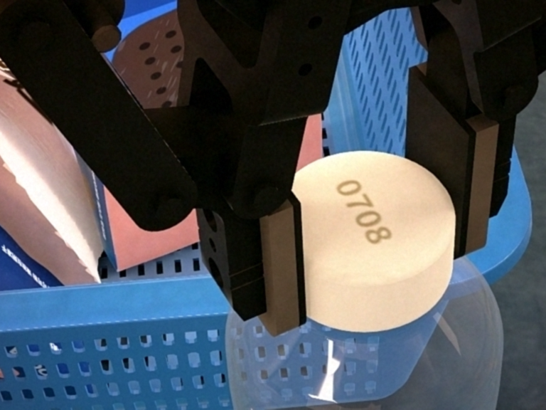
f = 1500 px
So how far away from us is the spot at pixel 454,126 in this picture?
It's about 28.5 centimetres away.
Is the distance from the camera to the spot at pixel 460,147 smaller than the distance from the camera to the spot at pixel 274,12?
nope
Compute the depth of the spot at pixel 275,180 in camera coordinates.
It's 26.1 centimetres away.
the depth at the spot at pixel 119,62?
It's 53.4 centimetres away.
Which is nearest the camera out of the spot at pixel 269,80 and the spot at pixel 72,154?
It's the spot at pixel 269,80.
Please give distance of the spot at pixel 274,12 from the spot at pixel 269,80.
The distance is about 1.2 centimetres.
